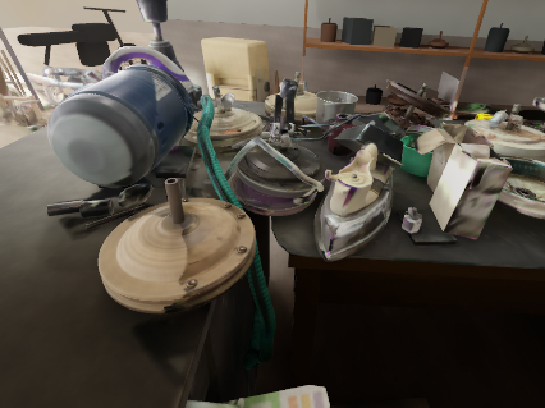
Please, the length of the clothes iron seen at 343,220? Spell it out.
=> One hundred ninety-two millimetres
In the real world, how wide is the clothes iron seen at 343,220? Spell it out.
=> One hundred twenty-three millimetres
Please work out how wide the beige disc seen at 197,264 is. Spell it out.
=> One hundred eighty-two millimetres
